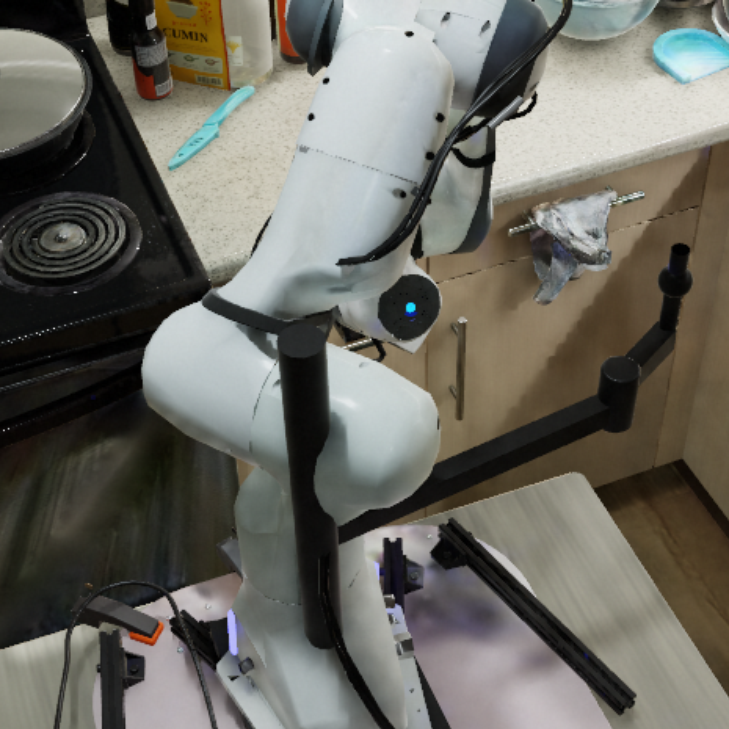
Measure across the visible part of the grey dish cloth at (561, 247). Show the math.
Physical size ≈ 10.3 cm
Endpoints: (531, 249), (606, 246)
Size in pixels = √((606 - 531)² + (249 - 246)²) = 75 px
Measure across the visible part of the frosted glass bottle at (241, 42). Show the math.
Physical size ≈ 6.5 cm
Endpoints: (225, 44), (270, 41)
Size in pixels = √((270 - 225)² + (44 - 41)²) = 45 px
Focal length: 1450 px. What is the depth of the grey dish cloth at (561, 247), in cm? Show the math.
Depth = focal length × physical size / size in pixels = 1450 × 10.3 / 75 = 199.1 cm
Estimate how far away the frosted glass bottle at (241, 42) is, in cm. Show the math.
Depth = focal length × physical size / size in pixels = 1450 × 6.5 / 45 = 209.4 cm
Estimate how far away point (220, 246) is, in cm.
180.1
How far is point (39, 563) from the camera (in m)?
1.881
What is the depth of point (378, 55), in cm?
107.1
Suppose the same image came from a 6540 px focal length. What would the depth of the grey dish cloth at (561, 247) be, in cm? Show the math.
Depth = focal length × physical size / size in pixels = 6540 × 10.3 / 75 = 898.2 cm
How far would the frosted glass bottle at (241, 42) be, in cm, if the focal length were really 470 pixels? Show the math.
Depth = focal length × physical size / size in pixels = 470 × 6.5 / 45 = 67.9 cm
